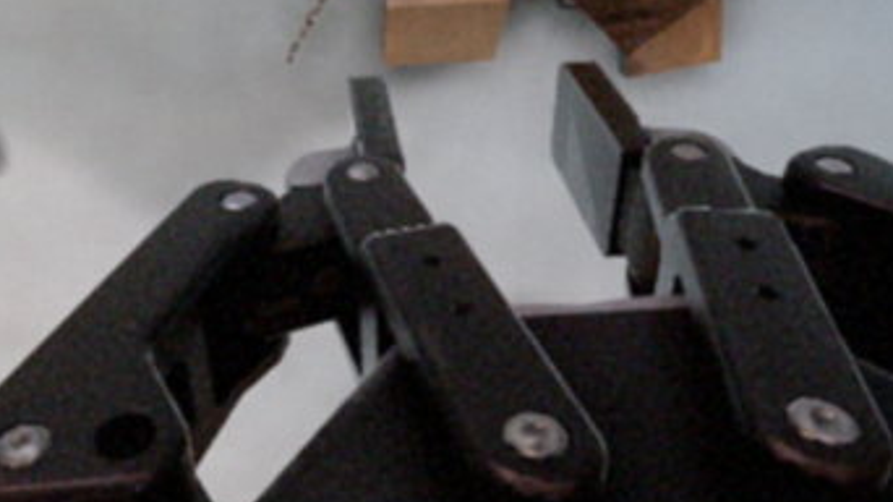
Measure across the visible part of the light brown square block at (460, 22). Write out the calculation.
Real span ≈ 2.8 cm
Edges: (384, 26), (503, 20)
Apparent span = √((503 - 384)² + (26 - 20)²) = 119 px
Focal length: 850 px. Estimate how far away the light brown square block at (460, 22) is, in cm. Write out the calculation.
Distance from the camera = focal length × real span / apparent span = 850 × 2.8 / 119 = 20.0 cm
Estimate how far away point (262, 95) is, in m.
0.223
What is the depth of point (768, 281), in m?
0.091
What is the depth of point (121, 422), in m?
0.084
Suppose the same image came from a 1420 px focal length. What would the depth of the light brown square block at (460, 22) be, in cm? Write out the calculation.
Distance from the camera = focal length × real span / apparent span = 1420 × 2.8 / 119 = 33.4 cm
